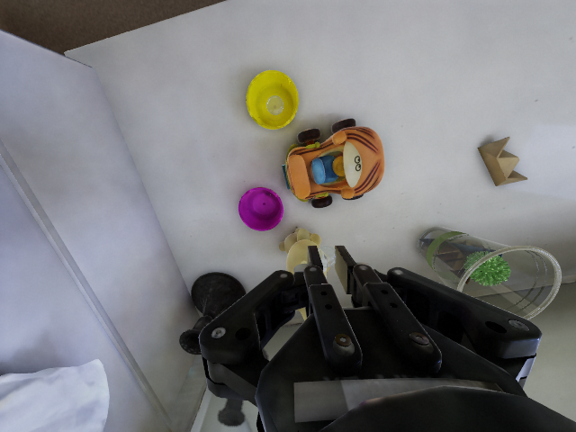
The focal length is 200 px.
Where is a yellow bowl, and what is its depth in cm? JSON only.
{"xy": [256, 98], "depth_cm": 24.8}
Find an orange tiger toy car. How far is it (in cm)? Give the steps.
Pixel: (361, 158)
Opposite edges: (284, 175), (383, 151)
Size in pixels = √((383 - 284)² + (175 - 151)²) = 102 px
Real size ≈ 11.6 cm
Depth = focal length · real size / size in pixels = 200 · 11.6 / 102 = 22.7 cm
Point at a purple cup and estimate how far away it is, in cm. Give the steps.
Pixel: (267, 202)
Opposite edges: (238, 209), (283, 209)
Size in pixels = 283 - 238 = 45 px
Real size ≈ 6.1 cm
Depth = focal length · real size / size in pixels = 200 · 6.1 / 45 = 27.1 cm
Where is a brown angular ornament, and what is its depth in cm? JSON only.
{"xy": [489, 152], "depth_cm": 25.5}
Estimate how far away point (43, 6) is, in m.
0.935
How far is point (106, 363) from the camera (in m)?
0.177
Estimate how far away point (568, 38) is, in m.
0.229
